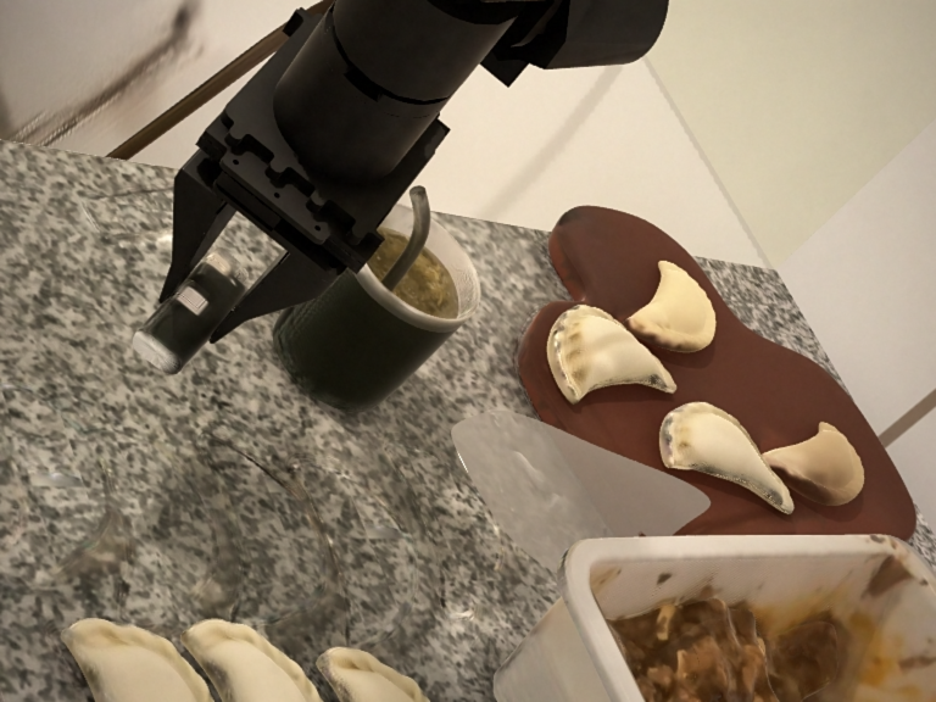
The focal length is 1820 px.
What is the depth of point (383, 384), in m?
0.91
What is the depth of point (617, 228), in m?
1.19
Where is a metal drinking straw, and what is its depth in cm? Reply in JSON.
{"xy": [418, 238], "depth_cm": 83.9}
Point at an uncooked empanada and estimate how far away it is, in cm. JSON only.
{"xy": [616, 356], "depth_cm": 103.6}
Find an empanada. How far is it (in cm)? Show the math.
Location: (806, 463)
Opposite edges: (802, 442), (837, 505)
Size in the image = sqrt((837 - 802)**2 + (505 - 442)**2) = 72 px
Physical size ~ 4.4 cm
Distance from the camera = focal length * physical size / size in the image = 1820 * 4.4 / 72 = 111.2 cm
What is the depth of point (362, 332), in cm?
87.9
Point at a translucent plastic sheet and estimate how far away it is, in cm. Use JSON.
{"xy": [513, 455], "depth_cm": 97.2}
